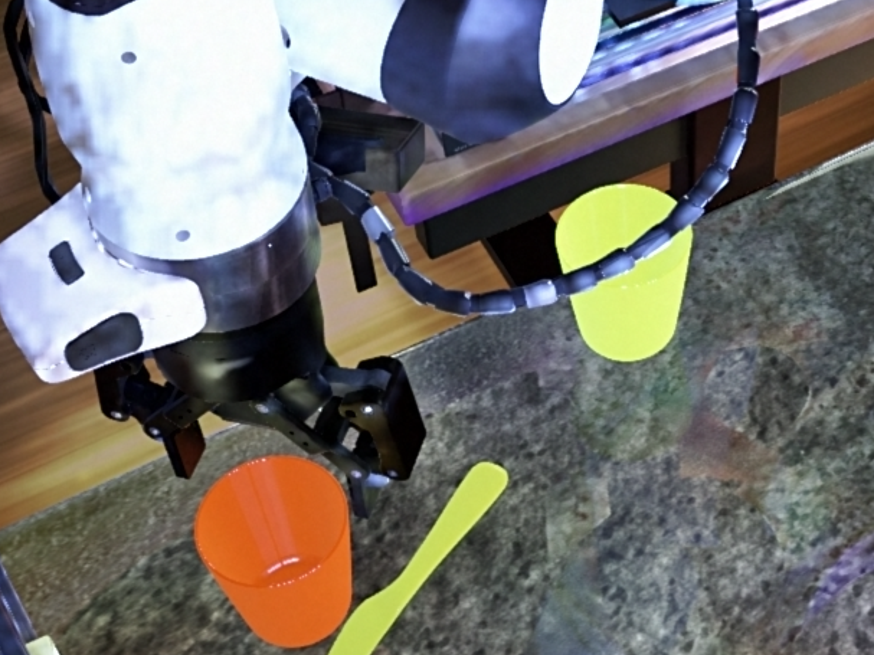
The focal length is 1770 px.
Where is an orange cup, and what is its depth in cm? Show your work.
Pixel: (262, 547)
Edge pixels: (268, 456), (278, 646)
Span in the image = √((278 − 268)² + (646 − 456)²) = 190 px
Real span ≈ 9.9 cm
Distance from the camera = focal length × real span ÷ span in the image = 1770 × 9.9 ÷ 190 = 92.2 cm
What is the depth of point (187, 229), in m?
0.660
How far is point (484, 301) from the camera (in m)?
0.710
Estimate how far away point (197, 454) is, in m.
0.868
